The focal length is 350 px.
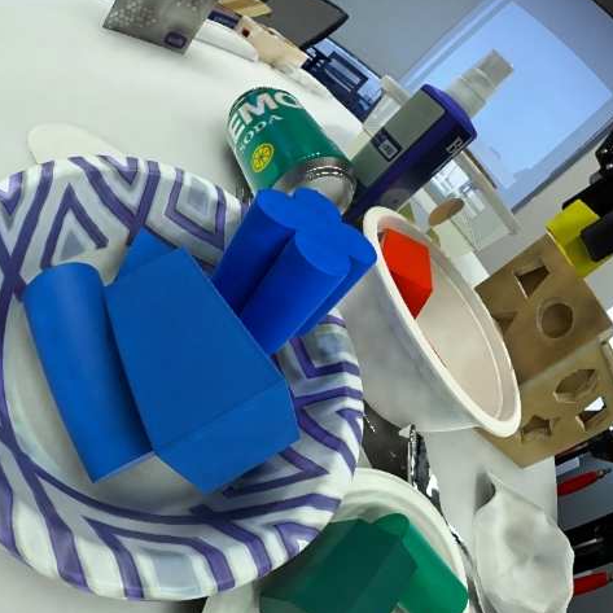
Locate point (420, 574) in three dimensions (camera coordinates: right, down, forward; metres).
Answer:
(0.047, 0.104, 0.102)

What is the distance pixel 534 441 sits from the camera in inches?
10.04

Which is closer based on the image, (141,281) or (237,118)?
(141,281)

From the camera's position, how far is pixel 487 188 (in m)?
0.28

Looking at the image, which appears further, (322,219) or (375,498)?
(375,498)

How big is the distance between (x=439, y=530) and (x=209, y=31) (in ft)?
2.22

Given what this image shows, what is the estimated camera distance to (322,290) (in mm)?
93

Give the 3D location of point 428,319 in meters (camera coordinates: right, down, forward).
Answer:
(0.095, 0.010, 0.259)

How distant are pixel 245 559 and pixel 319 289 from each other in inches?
2.78

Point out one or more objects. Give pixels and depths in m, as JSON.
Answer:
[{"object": "green block", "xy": [305, 609], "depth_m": 0.067}, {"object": "cube tissue box", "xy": [149, 14], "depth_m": 0.279}, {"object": "white crumpled tissue", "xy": [528, 579], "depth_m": 0.155}, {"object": "blue clover block", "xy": [301, 245], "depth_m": 0.090}]

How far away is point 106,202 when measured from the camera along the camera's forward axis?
113 mm

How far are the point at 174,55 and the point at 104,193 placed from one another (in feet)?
1.18

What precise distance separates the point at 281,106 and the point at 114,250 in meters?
0.15

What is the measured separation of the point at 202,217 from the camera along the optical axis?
0.461 ft

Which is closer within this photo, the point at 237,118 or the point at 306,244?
the point at 306,244

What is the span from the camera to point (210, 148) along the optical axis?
23.9cm

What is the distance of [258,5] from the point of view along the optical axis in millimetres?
703

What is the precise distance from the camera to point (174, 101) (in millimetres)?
251
